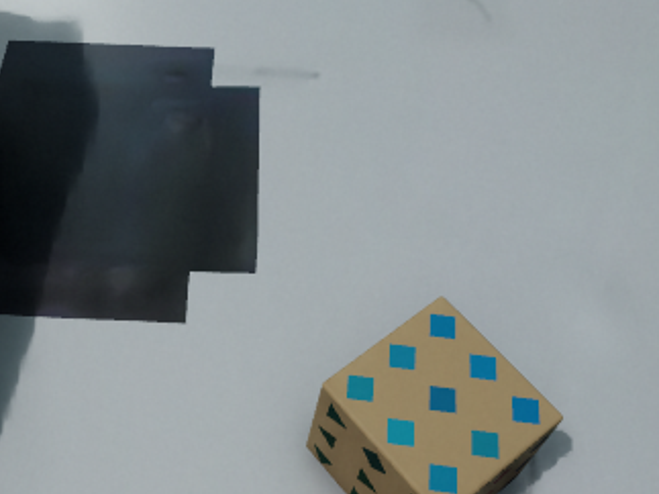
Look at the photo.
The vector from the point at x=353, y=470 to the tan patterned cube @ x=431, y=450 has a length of 0.04 m.
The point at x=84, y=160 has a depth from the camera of 0.45 m.
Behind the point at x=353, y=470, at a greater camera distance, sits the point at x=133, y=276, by 0.06 m.
